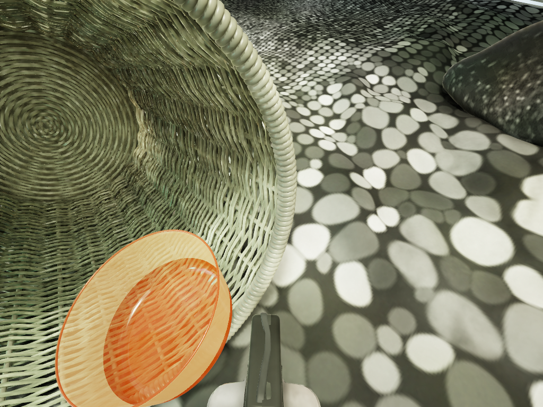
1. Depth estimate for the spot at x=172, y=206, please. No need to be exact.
29 centimetres
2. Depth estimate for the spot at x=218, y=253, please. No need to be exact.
24 centimetres
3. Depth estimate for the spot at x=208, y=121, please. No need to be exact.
21 centimetres
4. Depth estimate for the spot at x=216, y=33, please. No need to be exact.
12 centimetres
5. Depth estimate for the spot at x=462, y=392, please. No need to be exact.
21 centimetres
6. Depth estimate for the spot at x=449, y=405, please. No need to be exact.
21 centimetres
